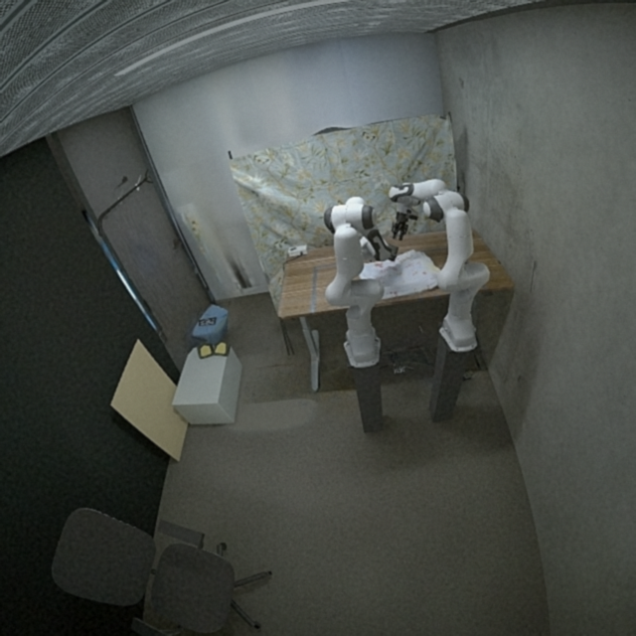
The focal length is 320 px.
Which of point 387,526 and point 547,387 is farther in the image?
point 387,526

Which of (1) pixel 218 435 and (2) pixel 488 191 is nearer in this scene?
(2) pixel 488 191

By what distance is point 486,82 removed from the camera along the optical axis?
4.405ft

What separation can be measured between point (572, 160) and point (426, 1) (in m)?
0.91

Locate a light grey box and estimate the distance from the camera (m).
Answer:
[196, 389], 2.322 m

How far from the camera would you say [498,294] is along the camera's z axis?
195.3 cm

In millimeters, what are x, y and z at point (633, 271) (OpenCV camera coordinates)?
(1082, -158, 690)

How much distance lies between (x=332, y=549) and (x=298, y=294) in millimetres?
1635

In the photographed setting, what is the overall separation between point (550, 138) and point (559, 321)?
0.87 metres

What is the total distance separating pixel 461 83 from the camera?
166.5cm

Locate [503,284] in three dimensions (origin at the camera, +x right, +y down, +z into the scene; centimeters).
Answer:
(113.2, -20.3, 169.9)

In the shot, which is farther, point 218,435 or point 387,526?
point 218,435

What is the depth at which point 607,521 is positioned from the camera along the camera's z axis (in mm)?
716

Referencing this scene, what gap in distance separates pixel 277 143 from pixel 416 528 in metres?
3.10

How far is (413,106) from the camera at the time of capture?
219.5cm

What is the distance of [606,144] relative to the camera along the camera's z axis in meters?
0.66

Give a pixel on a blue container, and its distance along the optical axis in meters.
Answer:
(210,321), 2.776 meters

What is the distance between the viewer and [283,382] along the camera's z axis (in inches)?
103.32

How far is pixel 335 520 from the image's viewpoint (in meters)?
1.72
